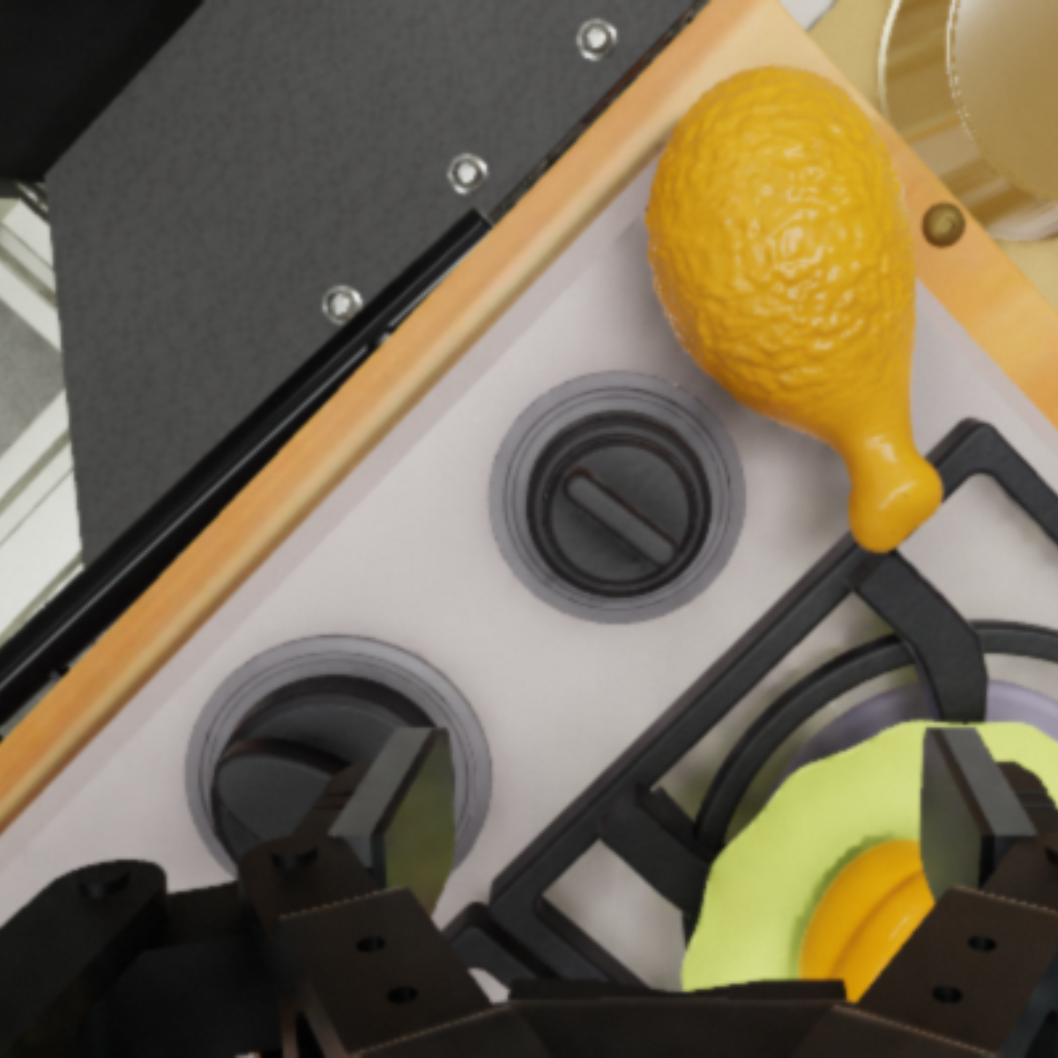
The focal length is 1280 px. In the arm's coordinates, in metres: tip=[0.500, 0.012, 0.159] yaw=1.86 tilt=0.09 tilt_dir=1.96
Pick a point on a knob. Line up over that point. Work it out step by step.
Knob: pixel (633, 464)
Going straight down, the gripper lands at: (656, 619)
Error right in the image ≈ -0.005 m
Error up in the image ≈ 0.036 m
Image right, in the arm's axes = (cos(yaw), sin(yaw)) = (cos(1.86), sin(1.86)) = (-0.285, 0.958)
Image up, in the arm's axes = (-sin(yaw), cos(yaw)) = (-0.958, -0.285)
Move = error right × image right + error up × image up = -0.005 × (-0.285, 0.958) + 0.036 × (-0.958, -0.285) = (-0.033, -0.015) m
New position = tip + move = (0.500, 0.012) + (-0.033, -0.015) = (0.467, -0.003) m
Distance to move = √((-0.033)² + (-0.015)²) = 0.036 m
Lined up before the move (within 0.02 m)? 0.036 ≥ 0.02, so no
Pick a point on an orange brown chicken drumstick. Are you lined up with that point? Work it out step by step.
Orange brown chicken drumstick: pixel (829, 345)
Going straight down, the gripper lands at: (656, 619)
Error right in the image ≈ 0.028 m
Error up in the image ≈ 0.060 m
Image right, in the arm's axes = (cos(yaw), sin(yaw)) = (cos(1.86), sin(1.86)) = (-0.285, 0.958)
Image up, in the arm's axes = (-sin(yaw), cos(yaw)) = (-0.958, -0.285)
Move = error right × image right + error up × image up = 0.028 × (-0.285, 0.958) + 0.060 × (-0.958, -0.285) = (-0.065, 0.010) m
New position = tip + move = (0.500, 0.012) + (-0.065, 0.010) = (0.435, 0.022) m
Distance to move = √((-0.065)² + 0.010²) = 0.066 m
Lined up (within 0.02 m)? 0.066 ≥ 0.02, so no
